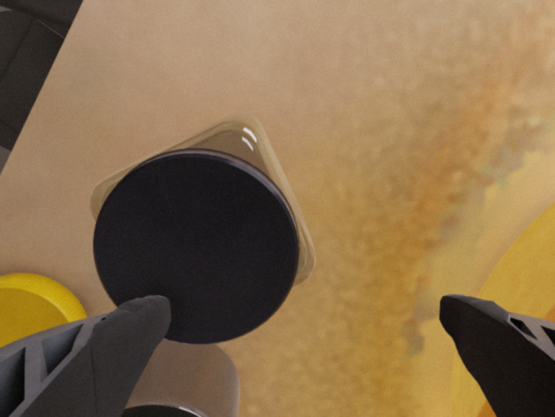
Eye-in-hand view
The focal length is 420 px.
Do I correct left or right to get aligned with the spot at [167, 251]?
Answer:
left
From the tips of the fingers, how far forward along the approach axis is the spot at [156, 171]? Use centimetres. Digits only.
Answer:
2.9
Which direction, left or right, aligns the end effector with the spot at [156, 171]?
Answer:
left
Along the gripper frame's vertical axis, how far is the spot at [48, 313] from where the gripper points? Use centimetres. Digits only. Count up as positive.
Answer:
-5.7
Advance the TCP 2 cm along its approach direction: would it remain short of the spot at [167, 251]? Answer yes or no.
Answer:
yes
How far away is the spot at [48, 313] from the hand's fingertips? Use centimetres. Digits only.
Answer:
18.9
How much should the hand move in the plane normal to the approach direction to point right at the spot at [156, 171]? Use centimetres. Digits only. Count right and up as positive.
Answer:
(-4.6, 4.1)
